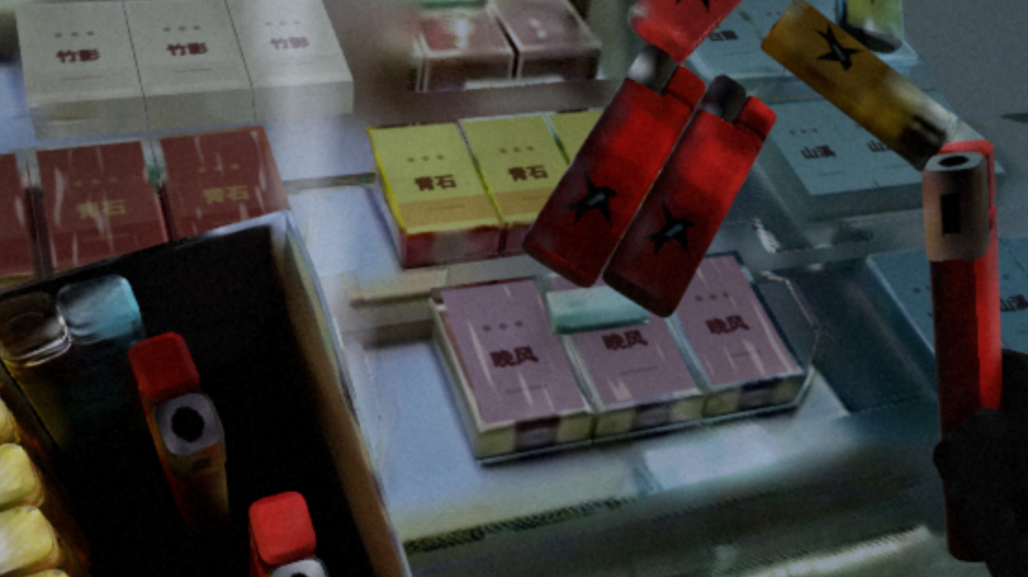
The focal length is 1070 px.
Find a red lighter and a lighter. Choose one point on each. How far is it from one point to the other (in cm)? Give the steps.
Red lighter: at (962, 208), depth ≈ 18.1 cm
Lighter: at (62, 344), depth ≈ 18.0 cm
Offset in the image plane ≈ 15.3 cm
Depth offset = 18.1 - 18.0 = 0.1 cm
Total distance = √(offset in the image plane² + depth offset²) = √(15.3² + 0.1²) = 15.3 cm
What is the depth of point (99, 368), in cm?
19.6
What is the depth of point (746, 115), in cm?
32.7
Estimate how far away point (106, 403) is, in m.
0.214
